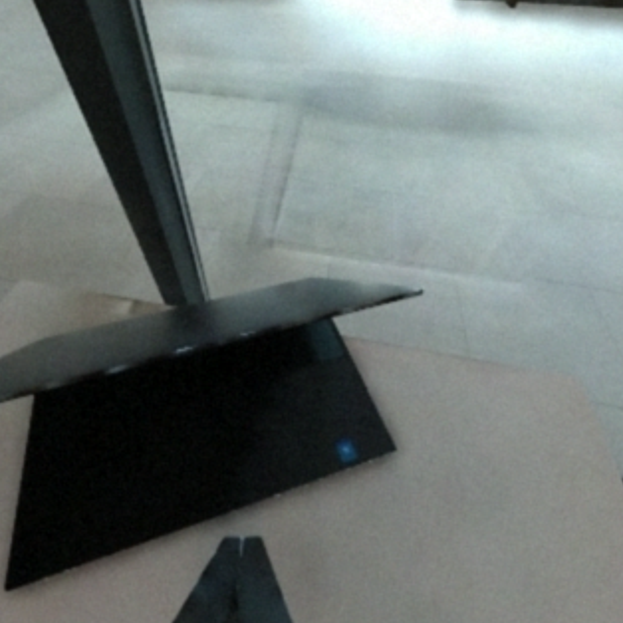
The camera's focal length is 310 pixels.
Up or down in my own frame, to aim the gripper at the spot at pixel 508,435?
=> down
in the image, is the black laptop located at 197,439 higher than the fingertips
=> yes
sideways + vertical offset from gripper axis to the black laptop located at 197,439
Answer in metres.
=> 0.071 left, 0.131 down
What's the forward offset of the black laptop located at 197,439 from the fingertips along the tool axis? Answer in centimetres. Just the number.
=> 25.0
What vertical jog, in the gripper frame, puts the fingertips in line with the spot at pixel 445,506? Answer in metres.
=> 0.187 down
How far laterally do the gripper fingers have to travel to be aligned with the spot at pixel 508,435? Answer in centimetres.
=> 27.9 right
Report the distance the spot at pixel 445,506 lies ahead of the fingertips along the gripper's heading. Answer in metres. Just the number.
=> 0.222
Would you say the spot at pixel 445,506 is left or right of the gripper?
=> right
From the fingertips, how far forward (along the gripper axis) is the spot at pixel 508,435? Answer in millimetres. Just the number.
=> 271
